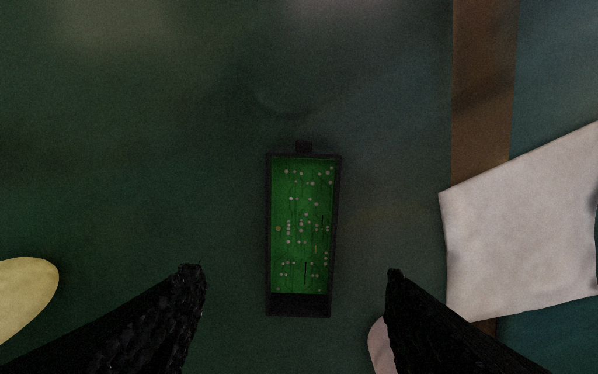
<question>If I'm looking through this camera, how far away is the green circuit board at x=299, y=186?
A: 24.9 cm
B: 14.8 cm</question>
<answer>B</answer>
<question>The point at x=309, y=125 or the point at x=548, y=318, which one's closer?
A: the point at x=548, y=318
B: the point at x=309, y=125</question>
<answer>B</answer>
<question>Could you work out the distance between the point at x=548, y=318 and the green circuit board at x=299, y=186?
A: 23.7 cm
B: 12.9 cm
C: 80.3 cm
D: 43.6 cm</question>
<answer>A</answer>
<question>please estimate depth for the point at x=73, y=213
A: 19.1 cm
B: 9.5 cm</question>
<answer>A</answer>
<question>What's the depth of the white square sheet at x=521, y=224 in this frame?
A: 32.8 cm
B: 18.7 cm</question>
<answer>B</answer>
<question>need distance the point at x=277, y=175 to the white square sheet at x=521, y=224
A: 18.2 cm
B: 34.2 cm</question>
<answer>A</answer>
